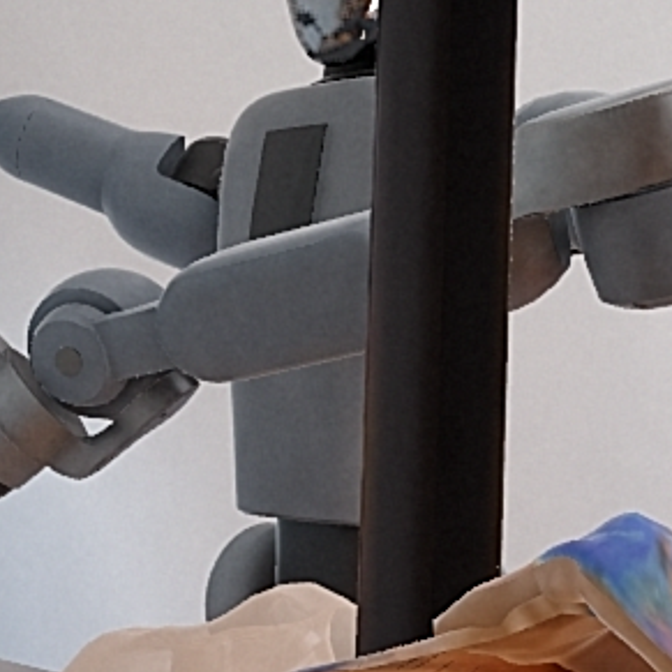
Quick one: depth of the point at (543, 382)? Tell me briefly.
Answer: The point at (543, 382) sits about 8.6 feet away.
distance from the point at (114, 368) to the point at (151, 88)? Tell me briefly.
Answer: Best guess: 3.8 feet.
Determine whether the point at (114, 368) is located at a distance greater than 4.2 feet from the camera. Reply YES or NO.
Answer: NO
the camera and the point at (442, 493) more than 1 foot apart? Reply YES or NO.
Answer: YES
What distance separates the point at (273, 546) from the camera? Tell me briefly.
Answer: About 4.0 feet from the camera.
